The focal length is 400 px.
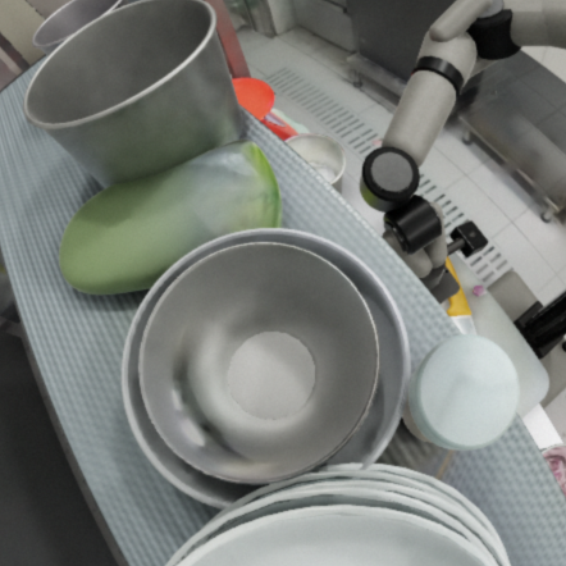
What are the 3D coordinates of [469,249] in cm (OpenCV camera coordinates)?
(25.8, -5.3, 51.9)

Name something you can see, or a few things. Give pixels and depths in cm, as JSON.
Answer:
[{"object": "spice jar", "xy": [443, 391], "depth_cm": 16.8}, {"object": "steel bowl", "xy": [250, 343], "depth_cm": 26.2}, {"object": "steel pot", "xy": [121, 85], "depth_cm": 35.2}]

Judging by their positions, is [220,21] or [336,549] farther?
[220,21]

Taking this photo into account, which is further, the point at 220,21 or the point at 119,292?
the point at 220,21

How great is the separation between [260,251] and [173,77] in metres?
0.125

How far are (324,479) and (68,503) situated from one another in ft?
5.380

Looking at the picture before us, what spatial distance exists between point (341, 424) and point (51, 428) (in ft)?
5.991

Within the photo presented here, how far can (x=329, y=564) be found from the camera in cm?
15.9

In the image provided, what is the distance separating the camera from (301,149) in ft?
2.563

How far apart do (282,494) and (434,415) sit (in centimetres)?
7.6

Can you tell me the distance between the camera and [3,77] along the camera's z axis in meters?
1.151

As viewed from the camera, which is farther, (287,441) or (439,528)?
(287,441)

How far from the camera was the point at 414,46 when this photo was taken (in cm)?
155.4

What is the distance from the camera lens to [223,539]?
0.140m

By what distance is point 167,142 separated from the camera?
26.9cm

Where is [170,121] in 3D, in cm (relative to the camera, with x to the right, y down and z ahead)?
(-7.2, -11.3, 25.5)

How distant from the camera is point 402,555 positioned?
0.500 ft

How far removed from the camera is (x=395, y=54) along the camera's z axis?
5.567ft
